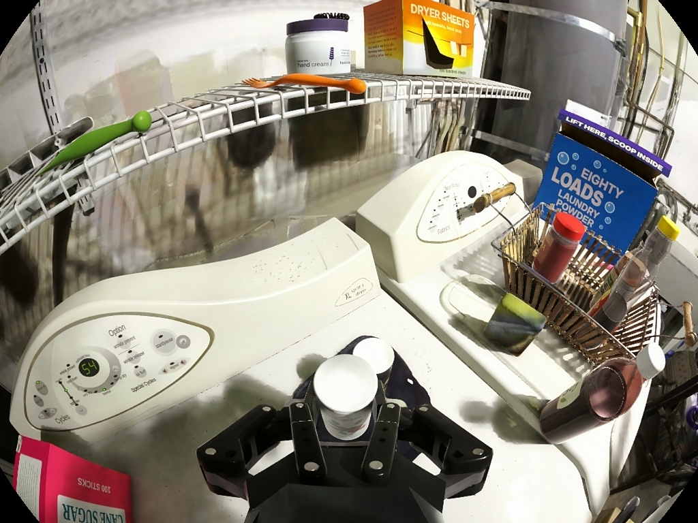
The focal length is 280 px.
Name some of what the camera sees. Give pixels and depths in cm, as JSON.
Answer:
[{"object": "green-grey sponge", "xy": [511, 336], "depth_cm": 32.7}, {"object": "yellow-orange box", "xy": [399, 33], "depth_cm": 30.3}, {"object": "white small canister", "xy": [353, 388], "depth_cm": 16.3}, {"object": "bottle", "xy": [628, 280], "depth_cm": 24.5}, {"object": "green utensil", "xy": [141, 124], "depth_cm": 14.6}, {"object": "basket", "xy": [510, 267], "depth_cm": 37.4}]

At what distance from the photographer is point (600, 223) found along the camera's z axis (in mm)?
474

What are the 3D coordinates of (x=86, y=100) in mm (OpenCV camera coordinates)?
(-440, -270, 261)

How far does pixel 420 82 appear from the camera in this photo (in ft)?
0.999

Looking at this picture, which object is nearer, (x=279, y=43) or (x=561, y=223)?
(x=561, y=223)

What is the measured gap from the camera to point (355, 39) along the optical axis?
0.519m

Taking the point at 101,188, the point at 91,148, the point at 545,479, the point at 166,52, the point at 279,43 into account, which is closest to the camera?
the point at 91,148

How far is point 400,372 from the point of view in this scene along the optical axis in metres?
0.343

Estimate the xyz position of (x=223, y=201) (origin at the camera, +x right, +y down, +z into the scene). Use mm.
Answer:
(-275, -133, 563)

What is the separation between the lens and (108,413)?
23.5 centimetres

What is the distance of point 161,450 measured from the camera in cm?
24.3

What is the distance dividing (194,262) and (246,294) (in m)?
0.345

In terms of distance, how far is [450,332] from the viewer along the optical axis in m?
0.385

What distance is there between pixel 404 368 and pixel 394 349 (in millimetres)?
32

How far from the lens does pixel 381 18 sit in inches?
12.42

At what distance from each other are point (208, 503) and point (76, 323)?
0.261 metres

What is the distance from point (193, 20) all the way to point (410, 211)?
0.522 m

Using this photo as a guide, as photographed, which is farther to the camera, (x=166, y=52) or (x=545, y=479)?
(x=166, y=52)
